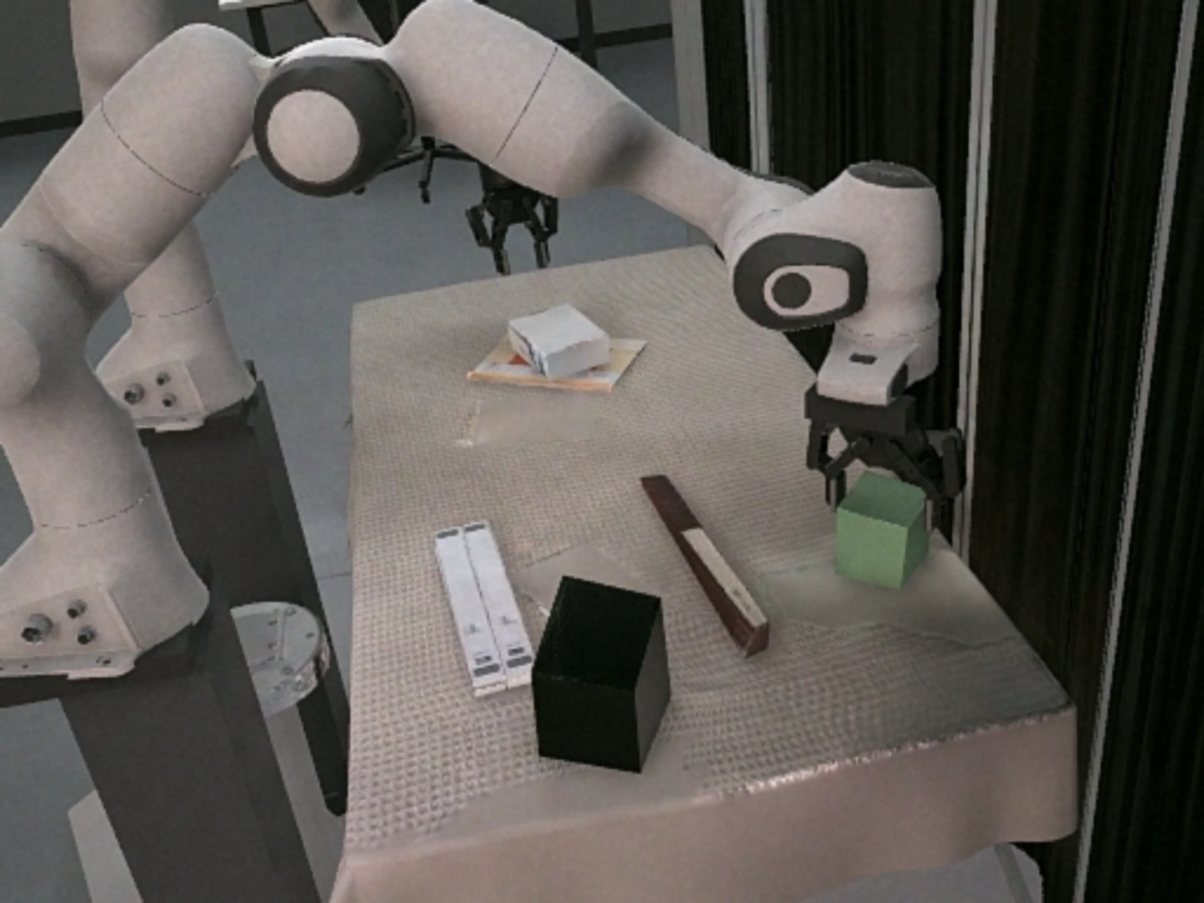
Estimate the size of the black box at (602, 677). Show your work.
Physical size ≈ 14.5 cm
Endpoints: (585, 763), (620, 588)
Size in pixels = sqrt((620 - 585)^2 + (763 - 588)^2) = 178 px
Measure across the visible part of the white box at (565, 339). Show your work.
Physical size ≈ 11.7 cm
Endpoints: (519, 353), (599, 329)
Size in pixels = sqrt((599 - 519)^2 + (353 - 329)^2) = 84 px
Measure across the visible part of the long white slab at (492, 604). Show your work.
Physical size ≈ 6.0 cm
Endpoints: (453, 615), (514, 599)
Size in pixels = sqrt((514 - 453)^2 + (615 - 599)^2) = 63 px
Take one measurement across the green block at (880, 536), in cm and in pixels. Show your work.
Physical size ≈ 10.4 cm
Endpoints: (870, 582), (894, 479)
Size in pixels = sqrt((894 - 870)^2 + (582 - 479)^2) = 106 px
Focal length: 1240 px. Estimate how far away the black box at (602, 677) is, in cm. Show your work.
Depth = focal length * physical size / size in pixels = 1240 * 14.5 / 178 = 101.0 cm
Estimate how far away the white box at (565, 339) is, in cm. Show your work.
Depth = focal length * physical size / size in pixels = 1240 * 11.7 / 84 = 172.7 cm
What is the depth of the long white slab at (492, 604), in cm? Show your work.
Depth = focal length * physical size / size in pixels = 1240 * 6.0 / 63 = 118.1 cm
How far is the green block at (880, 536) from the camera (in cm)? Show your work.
Depth = focal length * physical size / size in pixels = 1240 * 10.4 / 106 = 121.7 cm
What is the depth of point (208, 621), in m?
1.238
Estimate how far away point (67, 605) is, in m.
1.136
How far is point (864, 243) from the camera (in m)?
1.007
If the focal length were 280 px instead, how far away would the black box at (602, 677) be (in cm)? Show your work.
Depth = focal length * physical size / size in pixels = 280 * 14.5 / 178 = 22.8 cm
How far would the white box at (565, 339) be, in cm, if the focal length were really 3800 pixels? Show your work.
Depth = focal length * physical size / size in pixels = 3800 * 11.7 / 84 = 529.3 cm
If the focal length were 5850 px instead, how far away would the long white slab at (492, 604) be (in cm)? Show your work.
Depth = focal length * physical size / size in pixels = 5850 * 6.0 / 63 = 557.1 cm
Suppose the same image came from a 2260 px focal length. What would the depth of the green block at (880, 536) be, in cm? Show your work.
Depth = focal length * physical size / size in pixels = 2260 * 10.4 / 106 = 221.7 cm
